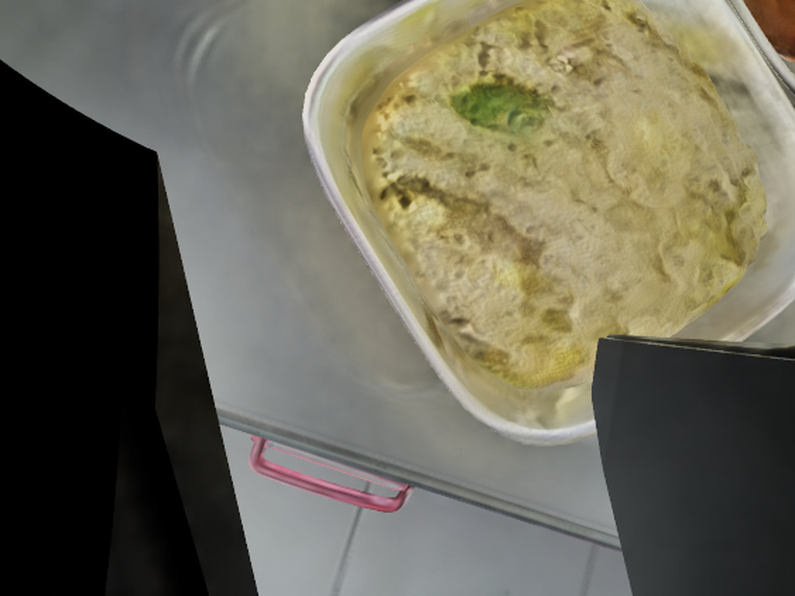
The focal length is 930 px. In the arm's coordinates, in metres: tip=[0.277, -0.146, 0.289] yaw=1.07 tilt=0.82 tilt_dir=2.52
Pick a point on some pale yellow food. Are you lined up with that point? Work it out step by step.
Pale yellow food: at (504, 157)
Where the gripper would land if lowered straight down: (349, 379)
Offset right in the picture ≈ 0.046 m
Offset up in the picture ≈ 0.066 m
Picture right, in the arm's axes = (cos(yaw), sin(yaw)) = (cos(1.07), sin(1.07)) = (0.480, 0.877)
Picture up, in the arm's axes = (-sin(yaw), cos(yaw)) = (-0.877, 0.480)
Move = offset right · picture right + offset up · picture up = 0.046 · (0.480, 0.877) + 0.066 · (-0.877, 0.480) = (-0.036, 0.072) m
Target = tip + move = (0.277, -0.146) + (-0.036, 0.072) = (0.241, -0.074) m
Length of the move = √((-0.036)² + 0.072²) = 0.080 m
Lined up (within 0.02 m)? 0.080 ≥ 0.02, so no
